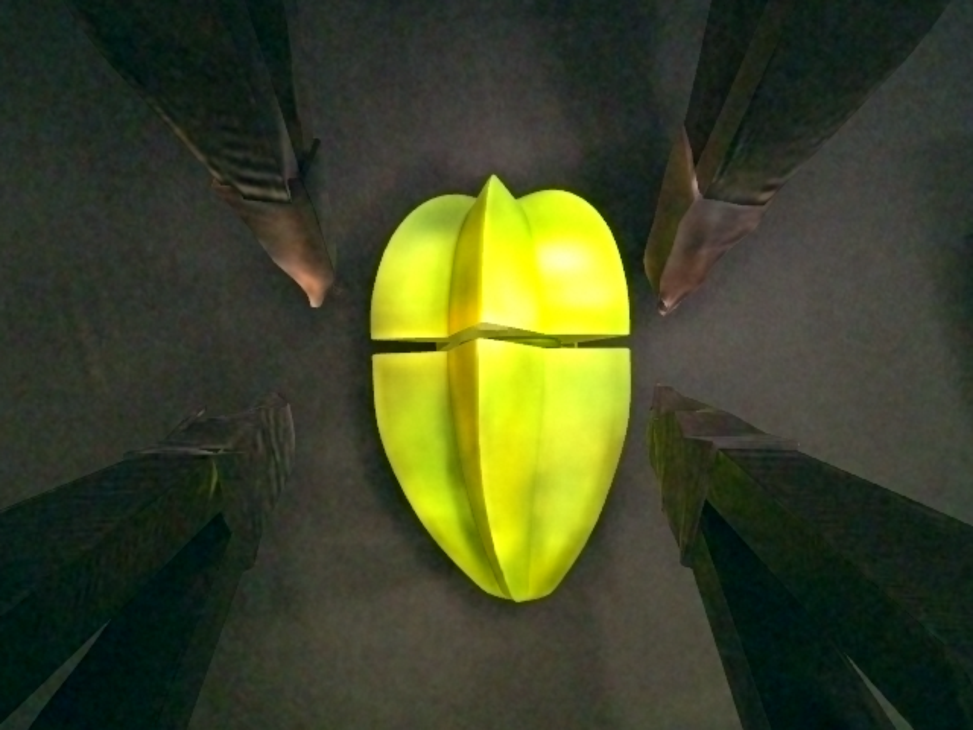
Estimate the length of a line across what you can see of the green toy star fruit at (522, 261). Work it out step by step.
True span ≈ 4.6 cm
Edges: (380, 265), (620, 259)
Span in the image = √((620 - 380)² + (265 - 259)²) = 240 px
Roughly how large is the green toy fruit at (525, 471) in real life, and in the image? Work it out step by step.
True span ≈ 4.3 cm
Edges: (389, 462), (612, 478)
Span in the image = √((612 - 389)² + (478 - 462)²) = 224 px
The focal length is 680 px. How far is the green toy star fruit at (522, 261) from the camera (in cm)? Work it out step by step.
Depth = focal length · true span / span in the image = 680 · 4.6 / 240 = 13.0 cm
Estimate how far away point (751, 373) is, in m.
0.157
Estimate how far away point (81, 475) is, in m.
0.153
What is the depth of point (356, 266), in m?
0.157
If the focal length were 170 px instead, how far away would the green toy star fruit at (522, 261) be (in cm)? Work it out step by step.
Depth = focal length · true span / span in the image = 170 · 4.6 / 240 = 3.3 cm
